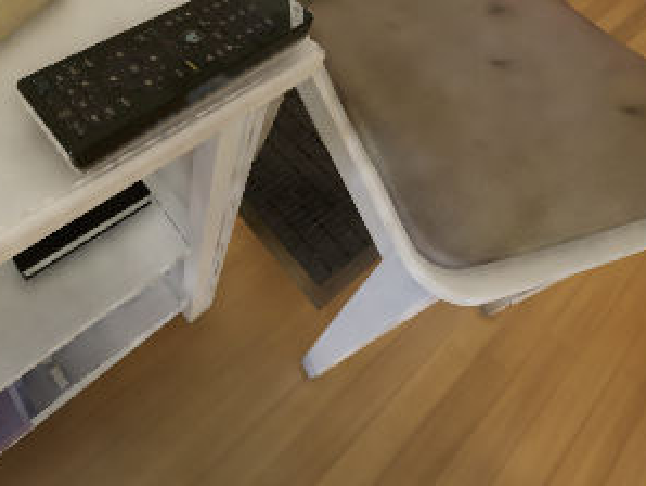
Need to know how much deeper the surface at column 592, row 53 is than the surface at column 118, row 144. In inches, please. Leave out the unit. 16.0
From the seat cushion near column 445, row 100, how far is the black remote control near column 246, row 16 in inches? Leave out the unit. 12.3
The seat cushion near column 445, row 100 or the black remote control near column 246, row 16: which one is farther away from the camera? seat cushion
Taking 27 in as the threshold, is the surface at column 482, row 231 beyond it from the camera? No.
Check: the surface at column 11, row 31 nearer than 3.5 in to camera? No.
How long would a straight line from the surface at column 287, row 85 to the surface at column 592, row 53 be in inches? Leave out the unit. 19.3
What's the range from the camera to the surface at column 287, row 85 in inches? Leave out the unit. 9.8
